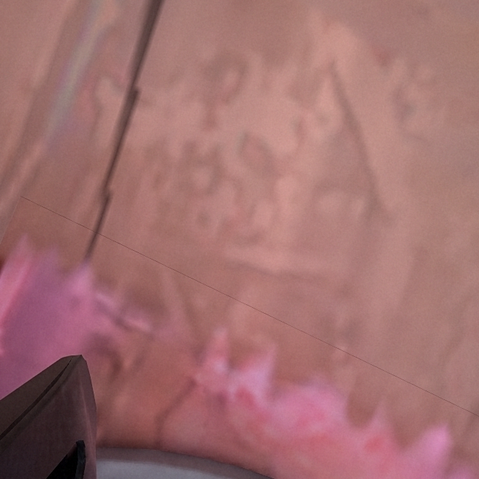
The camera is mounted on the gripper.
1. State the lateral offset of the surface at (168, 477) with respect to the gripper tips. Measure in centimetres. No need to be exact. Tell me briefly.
Something like 4cm to the left.
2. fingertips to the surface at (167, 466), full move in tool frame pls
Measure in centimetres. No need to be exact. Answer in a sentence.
It's 4cm to the left, 11cm down and 8cm forward in the gripper's frame.
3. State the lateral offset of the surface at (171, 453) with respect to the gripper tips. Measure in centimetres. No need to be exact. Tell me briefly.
Something like 4cm to the left.
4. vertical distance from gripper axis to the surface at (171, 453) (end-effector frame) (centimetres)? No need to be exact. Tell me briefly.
Around 12cm down, I think.
